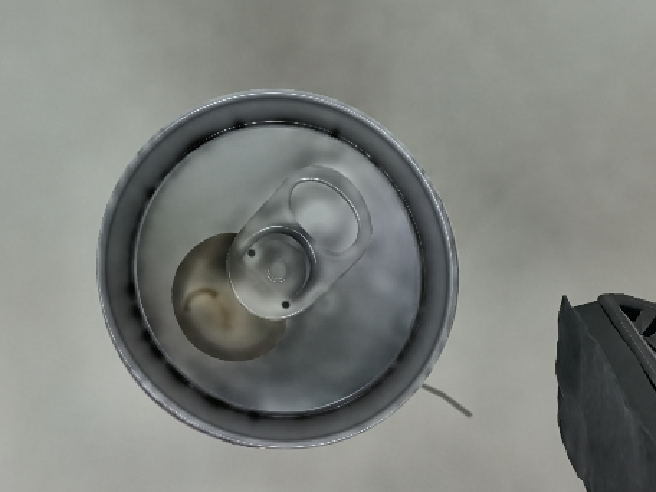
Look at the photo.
How much distance separates the camera from the spot at x=423, y=373?
Around 13.7 centimetres.
Let me know the depth of the spot at x=278, y=108.
The camera is 14.2 centimetres from the spot at x=278, y=108.
Please compare the spot at x=377, y=133 and the spot at x=68, y=271 and say which is nearer to the camera.
the spot at x=377, y=133
How far off is the spot at x=381, y=245 from whoever took this picture?
Roughly 14.2 centimetres from the viewpoint.
depth from camera for the spot at x=230, y=373
Approximately 14.1 centimetres.
Depth reading at the spot at x=194, y=400?
I'd say 14.0 centimetres.
